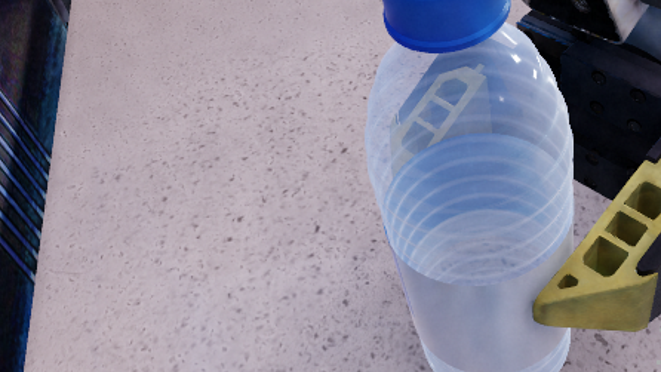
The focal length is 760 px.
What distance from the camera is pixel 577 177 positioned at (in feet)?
1.053

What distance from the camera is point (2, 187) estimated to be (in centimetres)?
48.1

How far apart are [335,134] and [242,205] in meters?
0.072

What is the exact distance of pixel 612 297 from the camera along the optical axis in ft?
0.782

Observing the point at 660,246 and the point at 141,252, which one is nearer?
the point at 660,246

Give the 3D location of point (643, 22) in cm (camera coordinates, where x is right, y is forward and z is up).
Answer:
(11.1, 26.8, 5.8)

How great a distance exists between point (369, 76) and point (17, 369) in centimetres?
27.6

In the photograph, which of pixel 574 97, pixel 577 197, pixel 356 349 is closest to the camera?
pixel 574 97

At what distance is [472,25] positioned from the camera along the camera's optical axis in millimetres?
181

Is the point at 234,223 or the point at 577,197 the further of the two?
the point at 234,223

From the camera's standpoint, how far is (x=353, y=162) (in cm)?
44.0

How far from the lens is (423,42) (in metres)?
0.186

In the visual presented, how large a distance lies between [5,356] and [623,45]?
0.364 metres

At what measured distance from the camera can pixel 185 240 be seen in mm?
425

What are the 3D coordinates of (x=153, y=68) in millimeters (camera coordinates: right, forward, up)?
(-122, 530, 81)

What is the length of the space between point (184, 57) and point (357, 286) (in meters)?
0.235

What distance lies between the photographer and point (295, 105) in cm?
48.0

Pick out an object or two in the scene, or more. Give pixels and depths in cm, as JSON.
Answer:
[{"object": "large clear bottle", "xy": [458, 157], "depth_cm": 20.1}]
